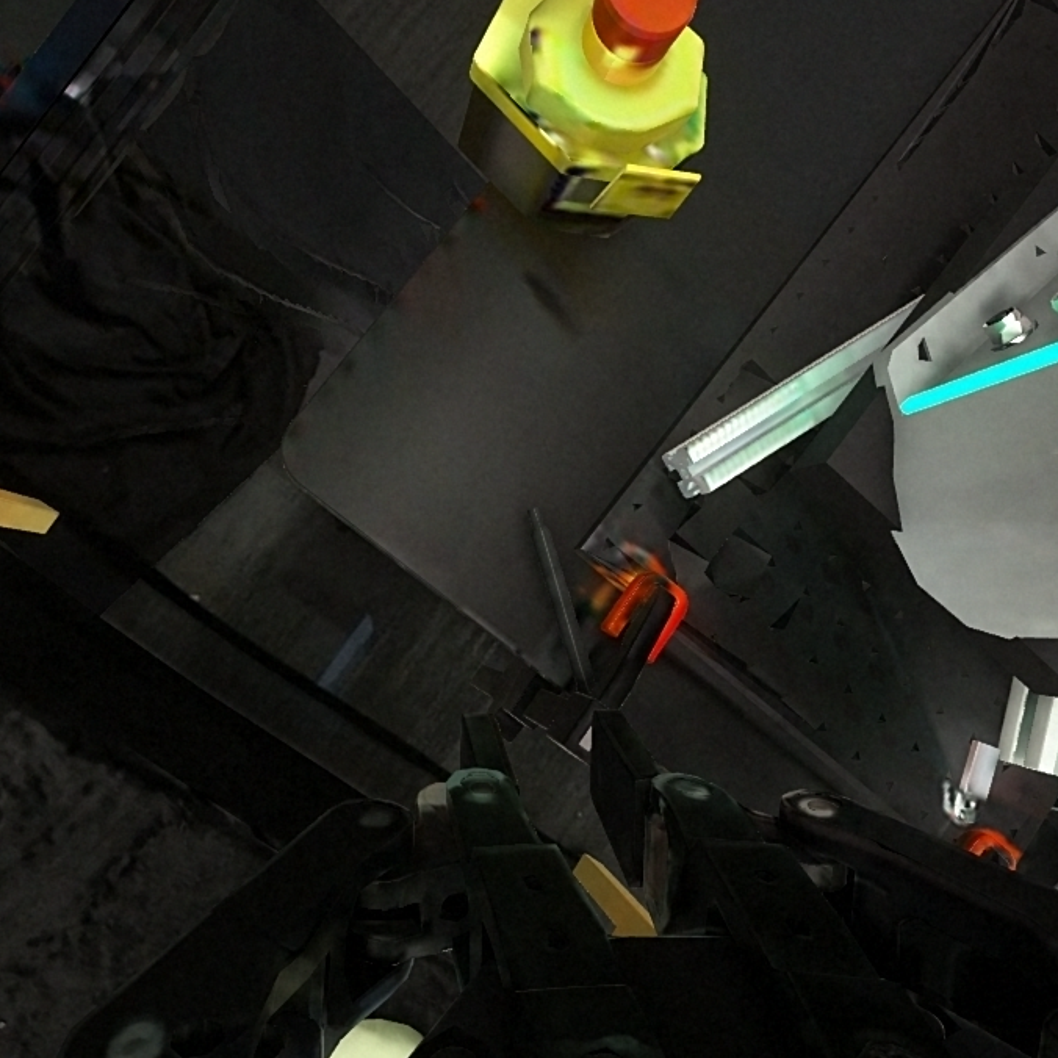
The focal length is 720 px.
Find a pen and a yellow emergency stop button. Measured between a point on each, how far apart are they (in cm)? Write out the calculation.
Pen: at (567, 612), depth ≈ 36.1 cm
Yellow emergency stop button: at (576, 55), depth ≈ 30.5 cm
Offset across the image ≈ 24.0 cm
Depth offset = 36.1 - 30.5 = 5.6 cm
Distance = √(offset across the image² + depth offset²) = √(24.0² + 5.6²) = 24.6 cm
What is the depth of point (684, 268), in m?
0.39
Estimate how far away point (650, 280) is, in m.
0.39
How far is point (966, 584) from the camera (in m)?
0.32
